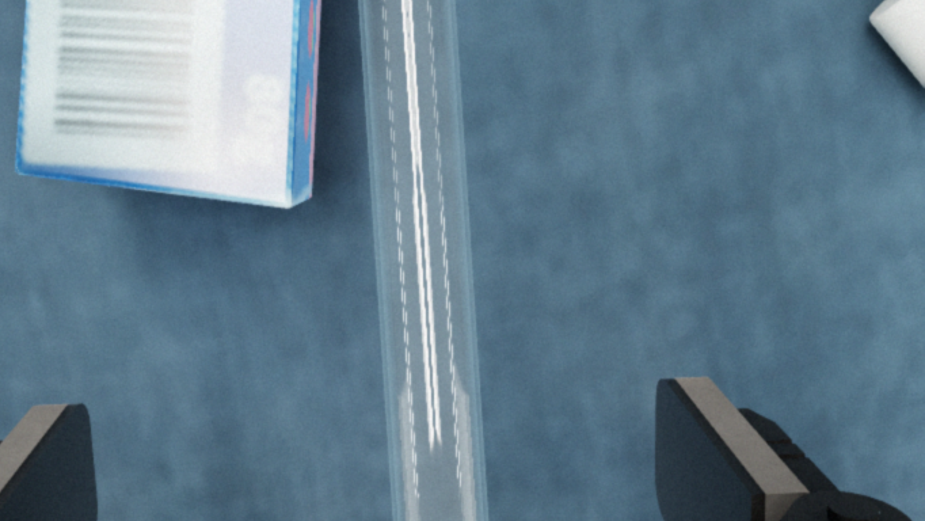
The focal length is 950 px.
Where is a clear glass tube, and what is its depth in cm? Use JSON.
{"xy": [425, 430], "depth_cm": 19.0}
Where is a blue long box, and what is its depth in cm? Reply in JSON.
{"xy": [136, 31], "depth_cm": 15.7}
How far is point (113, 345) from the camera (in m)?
0.209
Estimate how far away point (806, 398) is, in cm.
21.1
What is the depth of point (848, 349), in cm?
21.1
